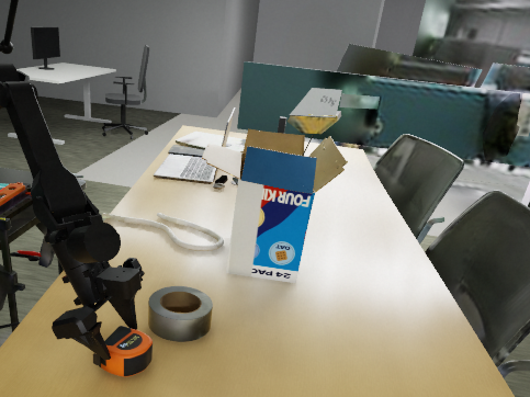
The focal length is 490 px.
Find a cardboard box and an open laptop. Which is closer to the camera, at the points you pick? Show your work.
Cardboard box: pixel (282, 181), depth ≈ 104.6 cm
Open laptop: pixel (168, 170), depth ≈ 181.8 cm
Compare the depths: 104.6 < 181.8
Closer to the camera: cardboard box
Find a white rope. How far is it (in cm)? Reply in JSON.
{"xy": [220, 241], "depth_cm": 128.6}
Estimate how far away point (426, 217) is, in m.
1.844
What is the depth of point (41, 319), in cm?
93.3
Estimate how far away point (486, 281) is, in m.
1.214
